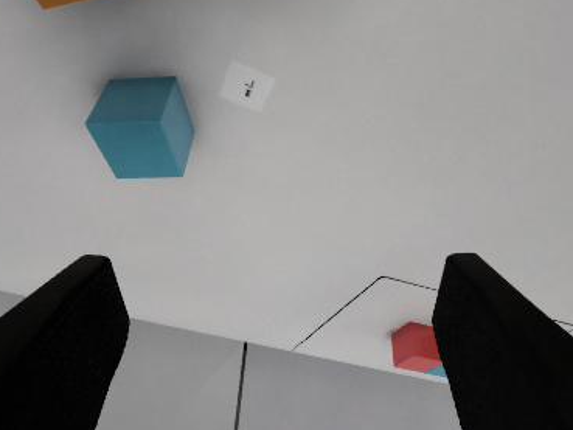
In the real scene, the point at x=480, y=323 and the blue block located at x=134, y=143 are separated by 20 centimetres, point to point.
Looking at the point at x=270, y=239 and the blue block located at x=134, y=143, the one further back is the point at x=270, y=239.
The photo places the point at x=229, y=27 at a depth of 22 centimetres.
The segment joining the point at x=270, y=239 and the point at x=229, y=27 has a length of 18 centimetres.
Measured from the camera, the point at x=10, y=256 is 41 centimetres away.
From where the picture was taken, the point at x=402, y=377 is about 60 centimetres away.
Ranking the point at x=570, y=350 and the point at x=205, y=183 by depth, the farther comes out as the point at x=205, y=183.
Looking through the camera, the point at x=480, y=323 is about 7 centimetres away.
